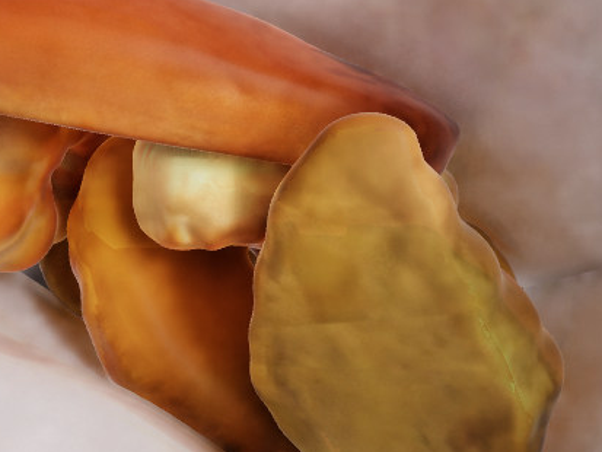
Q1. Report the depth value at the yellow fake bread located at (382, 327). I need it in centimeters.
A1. 12 centimeters

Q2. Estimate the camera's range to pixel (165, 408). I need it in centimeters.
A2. 16 centimeters

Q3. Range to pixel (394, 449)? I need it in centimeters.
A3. 14 centimeters

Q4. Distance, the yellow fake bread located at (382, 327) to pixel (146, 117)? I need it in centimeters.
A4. 7 centimeters

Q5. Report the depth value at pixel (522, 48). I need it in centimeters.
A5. 14 centimeters

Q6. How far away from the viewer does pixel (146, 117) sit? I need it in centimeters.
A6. 12 centimeters

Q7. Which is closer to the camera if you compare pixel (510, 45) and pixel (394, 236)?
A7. pixel (394, 236)

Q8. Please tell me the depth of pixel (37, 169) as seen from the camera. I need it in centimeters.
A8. 17 centimeters

